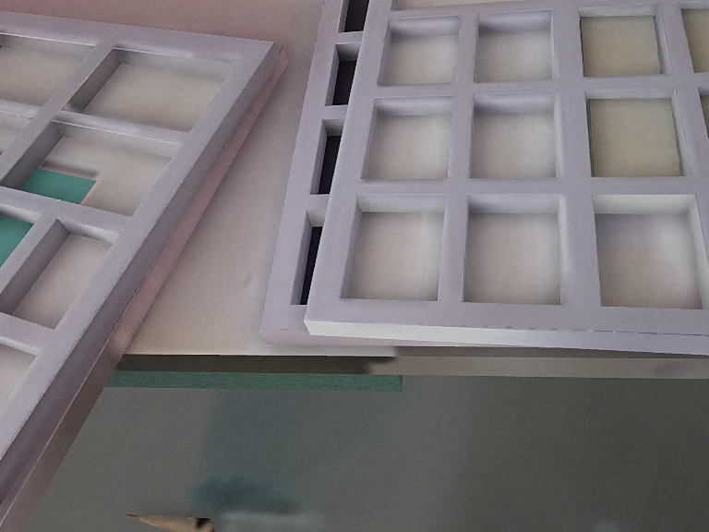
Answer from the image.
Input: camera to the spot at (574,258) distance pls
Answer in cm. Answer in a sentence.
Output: From where the picture was taken, the spot at (574,258) is about 26.3 centimeters away.
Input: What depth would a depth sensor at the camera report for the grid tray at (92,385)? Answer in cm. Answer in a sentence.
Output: From the look of it, the grid tray at (92,385) is 29.2 centimeters from the camera.
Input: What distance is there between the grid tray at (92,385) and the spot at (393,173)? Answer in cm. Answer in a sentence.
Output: The vector from the grid tray at (92,385) to the spot at (393,173) has a length of 17.5 centimeters.
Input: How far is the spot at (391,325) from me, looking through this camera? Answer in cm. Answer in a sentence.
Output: In this image, the depth of the spot at (391,325) is roughly 26.2 centimeters.
